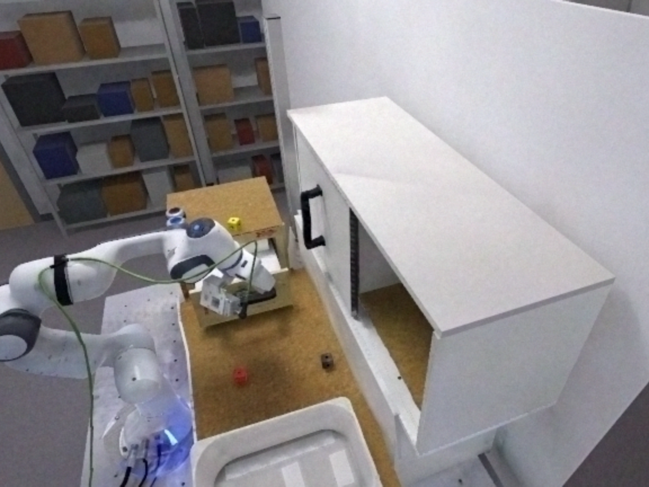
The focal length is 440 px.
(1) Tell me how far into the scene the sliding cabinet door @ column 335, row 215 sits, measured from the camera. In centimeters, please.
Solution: 115.0 cm
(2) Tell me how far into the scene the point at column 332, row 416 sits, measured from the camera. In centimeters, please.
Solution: 119.2 cm
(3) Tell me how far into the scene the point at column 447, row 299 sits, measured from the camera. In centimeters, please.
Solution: 72.9 cm
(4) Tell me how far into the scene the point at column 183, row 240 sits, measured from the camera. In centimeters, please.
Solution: 112.3 cm
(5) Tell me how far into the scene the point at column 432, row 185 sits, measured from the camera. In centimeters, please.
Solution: 102.9 cm
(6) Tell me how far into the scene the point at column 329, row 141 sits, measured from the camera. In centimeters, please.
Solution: 124.6 cm
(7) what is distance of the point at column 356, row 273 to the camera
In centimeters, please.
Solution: 112.2 cm
